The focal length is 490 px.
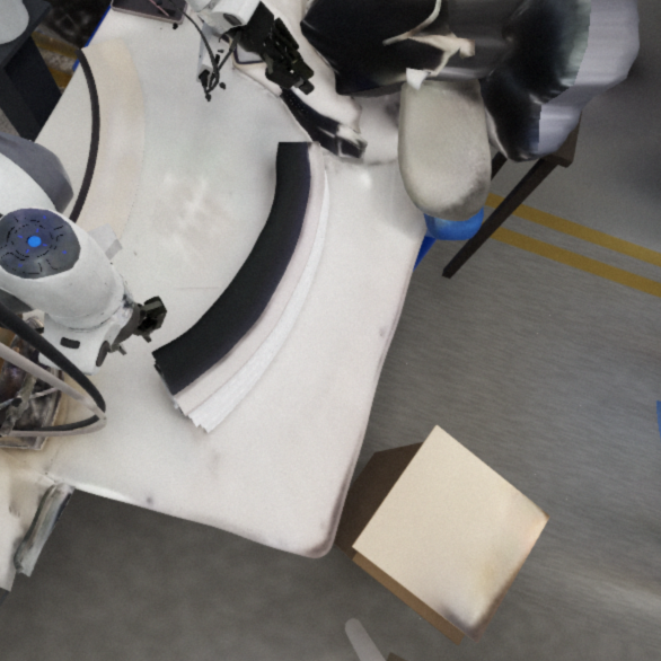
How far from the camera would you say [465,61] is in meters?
0.904

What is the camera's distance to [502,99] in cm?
93.6

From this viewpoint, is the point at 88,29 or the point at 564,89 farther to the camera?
the point at 88,29

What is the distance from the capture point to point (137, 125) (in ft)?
3.476

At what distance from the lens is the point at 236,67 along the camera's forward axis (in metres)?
1.119

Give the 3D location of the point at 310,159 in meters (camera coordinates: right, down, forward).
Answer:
(-0.041, -0.354, 1.017)

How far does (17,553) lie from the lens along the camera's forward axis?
802 millimetres

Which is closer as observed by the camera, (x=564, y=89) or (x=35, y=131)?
(x=564, y=89)

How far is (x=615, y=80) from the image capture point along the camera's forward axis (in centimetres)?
87.4

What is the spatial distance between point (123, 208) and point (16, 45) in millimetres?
468

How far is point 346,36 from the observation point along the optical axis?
925mm

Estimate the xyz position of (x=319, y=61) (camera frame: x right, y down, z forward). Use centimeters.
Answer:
(-2.4, -59.0, 107.6)

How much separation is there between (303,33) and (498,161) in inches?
40.71

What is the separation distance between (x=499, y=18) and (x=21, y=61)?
3.601 feet

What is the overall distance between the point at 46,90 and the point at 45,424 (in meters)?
0.953

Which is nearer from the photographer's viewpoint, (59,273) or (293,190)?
(59,273)

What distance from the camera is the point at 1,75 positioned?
117.6cm
